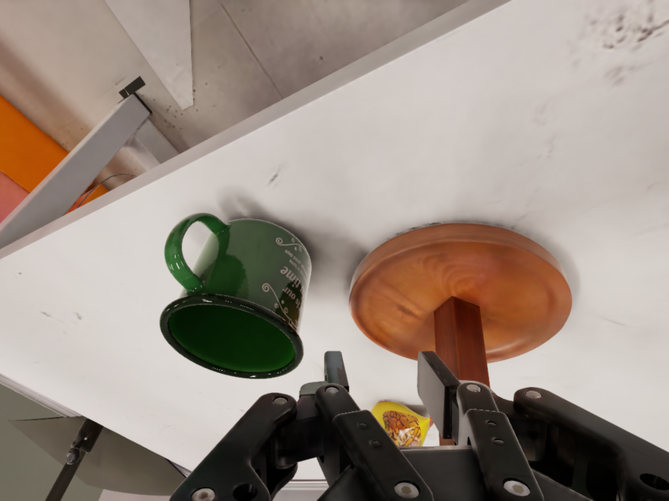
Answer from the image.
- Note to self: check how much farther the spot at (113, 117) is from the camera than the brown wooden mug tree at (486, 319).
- 46.4cm
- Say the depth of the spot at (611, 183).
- 23.9cm
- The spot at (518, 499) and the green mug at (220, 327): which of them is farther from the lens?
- the green mug at (220, 327)
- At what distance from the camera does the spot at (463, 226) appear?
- 26.3cm
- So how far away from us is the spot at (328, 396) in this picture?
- 14.8cm
